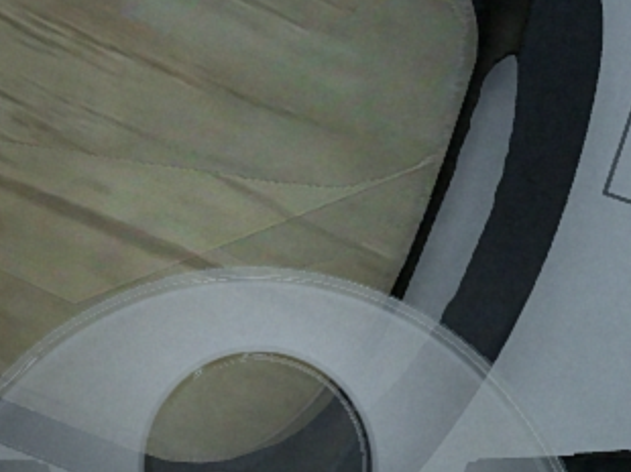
### how far is it pixel (271, 104) to pixel (121, 104)
A. 63 millimeters
B. 125 millimeters
C. 32 millimeters
D. 248 millimeters
A. 63 millimeters

### How far is pixel (259, 178) from me, looking through this camera?
A. 269 millimeters
B. 132 millimeters
C. 188 millimeters
D. 92 millimeters
A. 269 millimeters

### Depth to pixel (133, 232), please.
A. 260 millimeters
B. 131 millimeters
A. 260 millimeters

